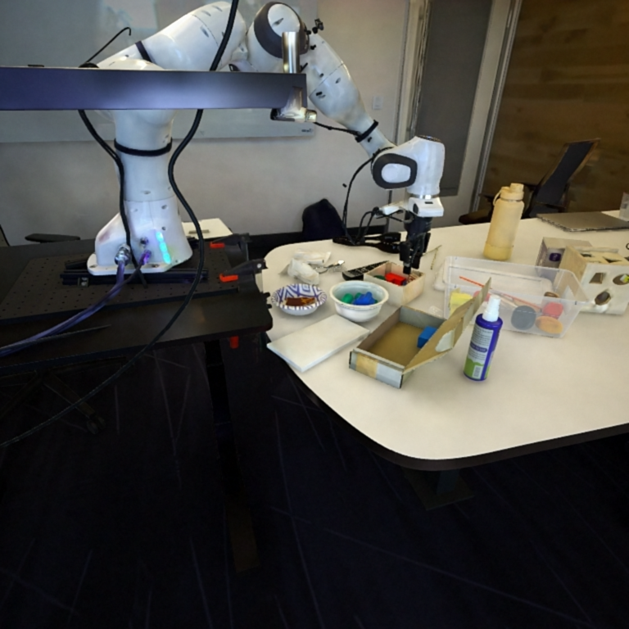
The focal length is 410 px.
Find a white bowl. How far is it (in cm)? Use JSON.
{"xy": [377, 290], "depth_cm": 110.8}
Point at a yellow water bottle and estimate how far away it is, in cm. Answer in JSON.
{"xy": [496, 248], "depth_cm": 142.7}
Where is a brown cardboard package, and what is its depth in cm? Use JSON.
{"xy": [392, 355], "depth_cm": 92.5}
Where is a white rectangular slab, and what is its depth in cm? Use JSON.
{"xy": [340, 335], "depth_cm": 98.3}
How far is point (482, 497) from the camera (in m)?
1.463
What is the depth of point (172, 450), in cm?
162.7
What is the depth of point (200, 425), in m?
1.750
